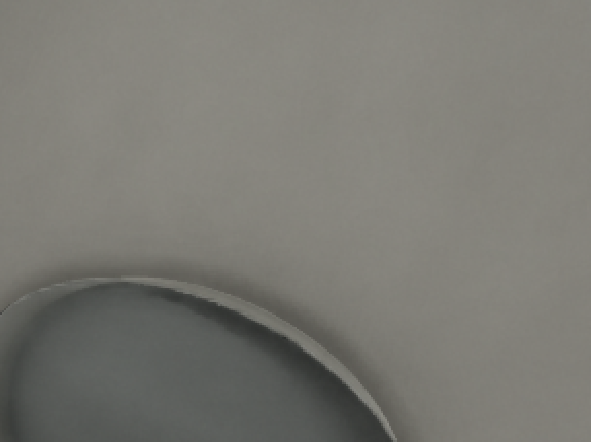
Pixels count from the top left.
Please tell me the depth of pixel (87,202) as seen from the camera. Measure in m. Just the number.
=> 0.169
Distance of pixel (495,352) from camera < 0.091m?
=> no
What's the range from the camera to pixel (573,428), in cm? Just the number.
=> 15.2
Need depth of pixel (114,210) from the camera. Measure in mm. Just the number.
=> 167
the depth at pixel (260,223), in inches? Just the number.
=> 6.2
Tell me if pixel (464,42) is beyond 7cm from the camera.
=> yes
